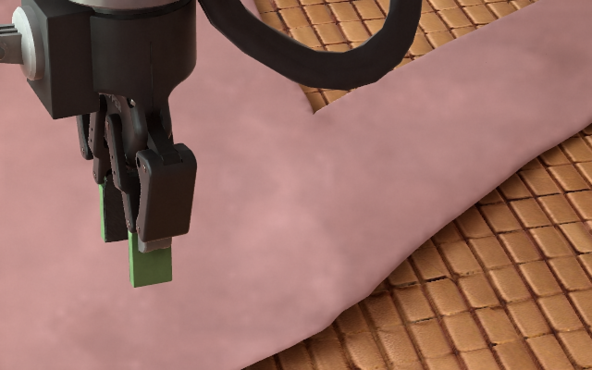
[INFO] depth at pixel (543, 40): 1331 mm.
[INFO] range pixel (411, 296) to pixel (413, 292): 4 mm.
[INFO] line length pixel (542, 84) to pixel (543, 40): 75 mm.
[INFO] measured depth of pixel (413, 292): 1065 mm.
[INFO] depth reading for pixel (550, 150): 1210 mm.
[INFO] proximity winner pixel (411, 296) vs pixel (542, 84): Pixel (411, 296).
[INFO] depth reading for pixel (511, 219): 1130 mm.
